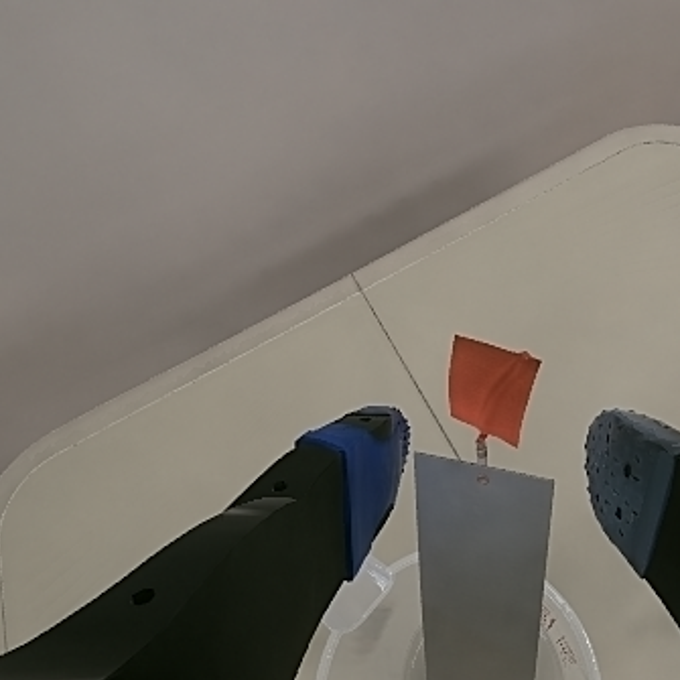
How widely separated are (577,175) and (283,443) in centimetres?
26.7

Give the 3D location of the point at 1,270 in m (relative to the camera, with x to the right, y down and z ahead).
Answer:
(-0.232, -0.051, 0.480)

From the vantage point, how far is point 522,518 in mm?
150

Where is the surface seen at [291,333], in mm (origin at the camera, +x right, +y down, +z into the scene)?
(-19, -3, 364)

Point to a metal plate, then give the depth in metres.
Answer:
(492, 538), 0.159 metres

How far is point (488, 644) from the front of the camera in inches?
7.15

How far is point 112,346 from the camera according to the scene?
574 millimetres

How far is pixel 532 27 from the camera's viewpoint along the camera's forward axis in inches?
17.65

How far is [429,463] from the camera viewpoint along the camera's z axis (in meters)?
0.16

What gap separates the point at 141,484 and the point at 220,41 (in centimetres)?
29.3

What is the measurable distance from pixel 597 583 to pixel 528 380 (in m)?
0.17

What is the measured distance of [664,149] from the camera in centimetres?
33.0

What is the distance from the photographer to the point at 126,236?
0.49 metres

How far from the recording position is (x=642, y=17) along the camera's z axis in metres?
0.47
